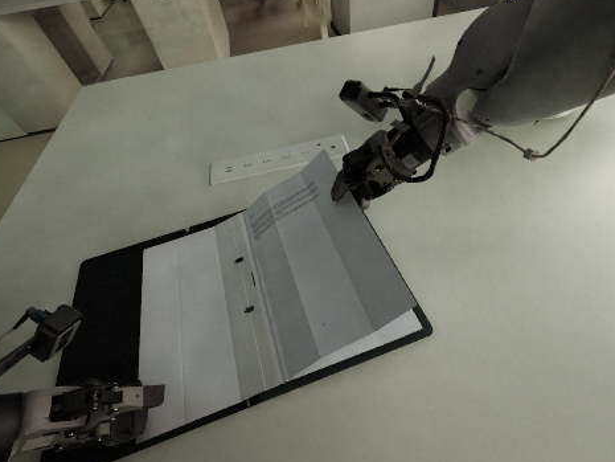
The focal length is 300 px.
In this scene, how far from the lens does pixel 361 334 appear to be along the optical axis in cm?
34.1

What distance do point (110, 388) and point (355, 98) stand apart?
17.43 inches

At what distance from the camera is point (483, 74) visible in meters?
0.26

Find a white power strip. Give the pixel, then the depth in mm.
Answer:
(333,143), 658 mm

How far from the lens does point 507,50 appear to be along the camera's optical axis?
24.8 centimetres

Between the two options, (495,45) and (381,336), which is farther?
(381,336)

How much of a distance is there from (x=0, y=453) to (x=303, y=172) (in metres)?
0.46

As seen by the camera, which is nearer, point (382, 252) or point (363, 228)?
point (382, 252)

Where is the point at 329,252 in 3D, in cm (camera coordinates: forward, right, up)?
(41.4, 3.2, -2.9)

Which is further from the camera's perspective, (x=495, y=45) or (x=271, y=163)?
(x=271, y=163)

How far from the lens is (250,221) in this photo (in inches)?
20.81

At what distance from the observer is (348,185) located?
41.0 cm

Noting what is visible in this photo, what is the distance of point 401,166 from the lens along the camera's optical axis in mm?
372

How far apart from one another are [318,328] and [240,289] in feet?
0.50

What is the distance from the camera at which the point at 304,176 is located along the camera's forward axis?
20.05 inches

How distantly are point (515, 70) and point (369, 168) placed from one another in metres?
0.17

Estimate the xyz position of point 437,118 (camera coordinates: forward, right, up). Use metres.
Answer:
(0.308, 0.135, 0.116)

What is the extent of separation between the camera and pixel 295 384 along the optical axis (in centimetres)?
37.4
